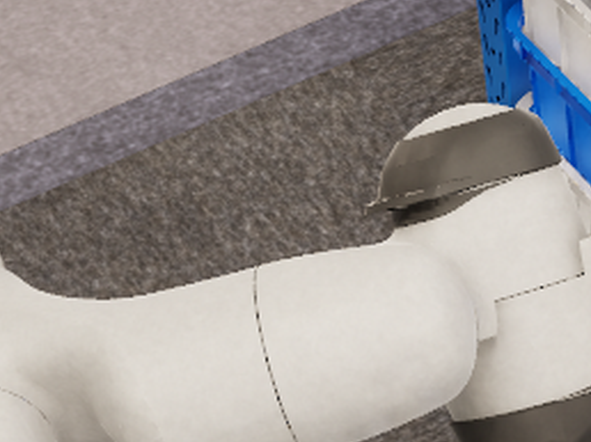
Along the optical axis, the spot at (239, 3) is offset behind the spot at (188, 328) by 2.10 metres.
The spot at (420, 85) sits 3.56 metres from the camera.
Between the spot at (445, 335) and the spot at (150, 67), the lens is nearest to the spot at (445, 335).
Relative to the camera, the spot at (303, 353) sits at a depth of 1.59 metres.
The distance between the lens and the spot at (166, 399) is 1.60 metres.
